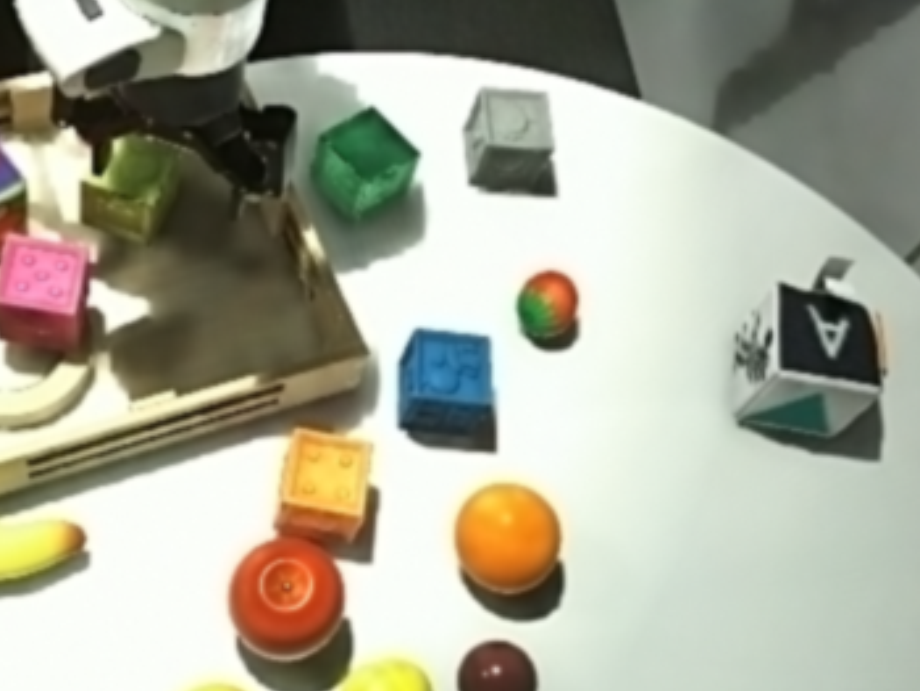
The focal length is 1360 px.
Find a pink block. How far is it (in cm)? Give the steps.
Location: (22, 311)
Opposite edges: (31, 344), (49, 240)
Size in pixels = √((49 - 31)² + (344 - 240)²) = 106 px
Physical size ≈ 7.0 cm
Distance = focal length · physical size / size in pixels = 1360 · 7.0 / 106 = 89.8 cm
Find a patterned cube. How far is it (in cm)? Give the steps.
Location: (816, 387)
Opposite edges: (734, 346), (885, 346)
Size in pixels = 885 - 734 = 151 px
Physical size ≈ 10.5 cm
Distance = focal length · physical size / size in pixels = 1360 · 10.5 / 151 = 94.6 cm
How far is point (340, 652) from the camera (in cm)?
87.1
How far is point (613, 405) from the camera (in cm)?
98.4
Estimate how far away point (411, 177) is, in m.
1.010
